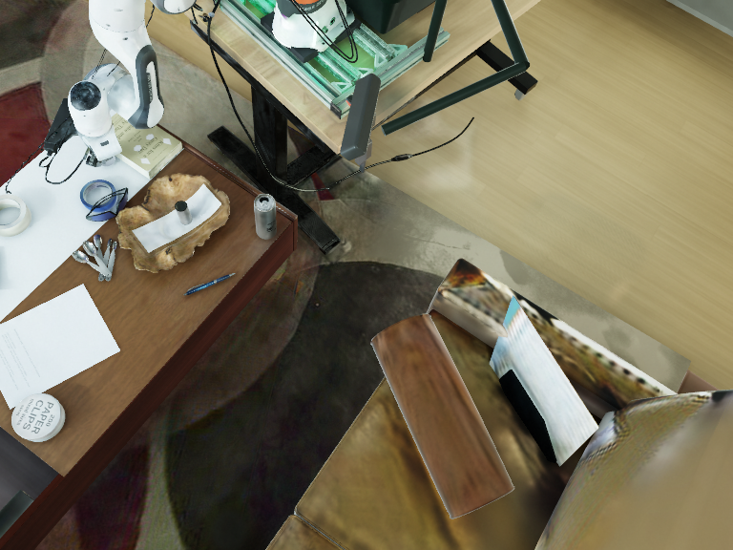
distance the white paper strip seen at (159, 232) to the silver can seen at (266, 203) (m):
0.32
sensor-to-silver can seen at (266, 203) distance (m):
1.75
the white paper strip seen at (159, 232) depth from viewpoint (m):
1.83
depth at the white paper sheet seen at (24, 371) (m):
1.65
the white paper sheet seen at (24, 371) → point (143, 219) length (m):
0.49
point (617, 264) minus point (143, 219) depth (m):
0.62
camera-nearest of point (232, 324) and point (598, 485):
point (598, 485)
